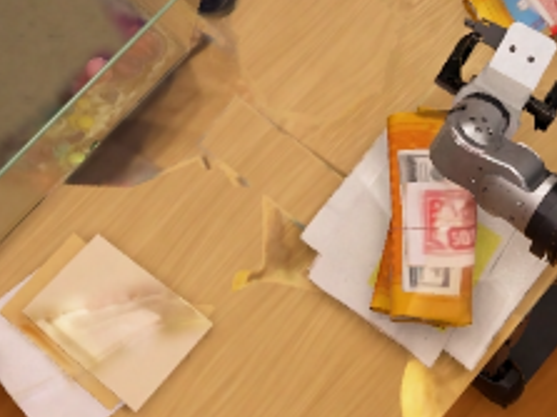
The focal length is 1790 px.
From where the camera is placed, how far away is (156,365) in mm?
1740

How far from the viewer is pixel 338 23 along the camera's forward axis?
1.887m

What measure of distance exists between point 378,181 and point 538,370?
0.880m

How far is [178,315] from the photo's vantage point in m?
1.759

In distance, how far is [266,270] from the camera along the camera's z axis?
1.794 meters

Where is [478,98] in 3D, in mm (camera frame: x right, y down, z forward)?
(179, -99, 1599)

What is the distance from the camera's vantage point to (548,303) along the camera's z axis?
263.8 cm

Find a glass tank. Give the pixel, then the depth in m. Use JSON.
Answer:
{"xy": [13, 76], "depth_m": 1.801}

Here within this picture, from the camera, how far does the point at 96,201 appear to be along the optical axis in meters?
1.790

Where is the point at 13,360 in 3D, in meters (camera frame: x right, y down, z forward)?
(-0.255, 0.147, 1.727)

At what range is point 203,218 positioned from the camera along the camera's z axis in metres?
1.801

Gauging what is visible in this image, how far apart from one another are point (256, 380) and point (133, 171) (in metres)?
0.246

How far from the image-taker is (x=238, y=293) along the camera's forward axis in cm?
178.2

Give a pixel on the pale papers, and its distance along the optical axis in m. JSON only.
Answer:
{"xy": [118, 343], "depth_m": 1.742}

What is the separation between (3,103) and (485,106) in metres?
0.506
